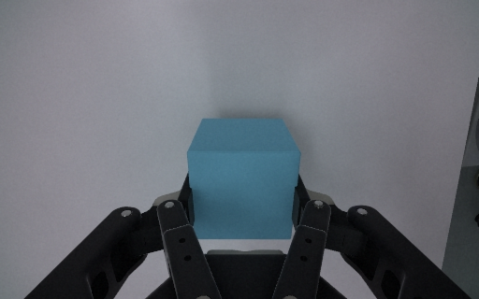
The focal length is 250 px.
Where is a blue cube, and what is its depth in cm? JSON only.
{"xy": [261, 185], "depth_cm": 13.8}
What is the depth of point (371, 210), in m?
0.12
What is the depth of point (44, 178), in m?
0.24
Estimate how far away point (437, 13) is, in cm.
18.3
